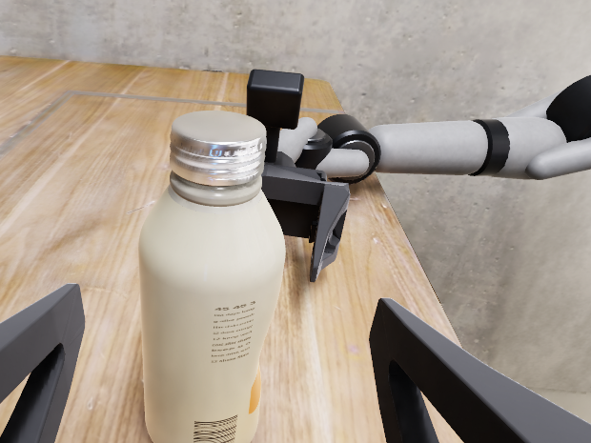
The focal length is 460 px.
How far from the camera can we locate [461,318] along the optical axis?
1.389 metres

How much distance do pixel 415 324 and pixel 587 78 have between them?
566 mm

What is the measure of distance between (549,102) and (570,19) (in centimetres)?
54.6

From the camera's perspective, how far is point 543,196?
1.208 metres

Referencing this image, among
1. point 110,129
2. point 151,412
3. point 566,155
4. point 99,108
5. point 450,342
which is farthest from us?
point 99,108

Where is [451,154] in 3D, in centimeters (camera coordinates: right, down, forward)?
(16.2, -7.1, 53.1)

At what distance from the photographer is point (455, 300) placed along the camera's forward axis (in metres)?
1.354

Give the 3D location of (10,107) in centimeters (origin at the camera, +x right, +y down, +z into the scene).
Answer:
(-44.6, -18.0, 66.5)

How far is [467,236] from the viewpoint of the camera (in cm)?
125.0

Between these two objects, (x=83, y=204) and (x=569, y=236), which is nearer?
(x=83, y=204)

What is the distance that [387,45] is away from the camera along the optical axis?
99.4cm

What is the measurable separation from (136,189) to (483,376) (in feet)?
1.548

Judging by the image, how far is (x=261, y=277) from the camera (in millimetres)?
189

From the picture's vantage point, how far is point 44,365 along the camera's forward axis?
9.6 cm

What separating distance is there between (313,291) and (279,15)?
72.5cm

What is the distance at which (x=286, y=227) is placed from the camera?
1.373ft

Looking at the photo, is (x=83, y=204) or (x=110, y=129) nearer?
(x=83, y=204)

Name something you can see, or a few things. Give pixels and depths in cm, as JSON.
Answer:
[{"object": "silver bottle cap", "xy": [224, 157], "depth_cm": 16.7}]
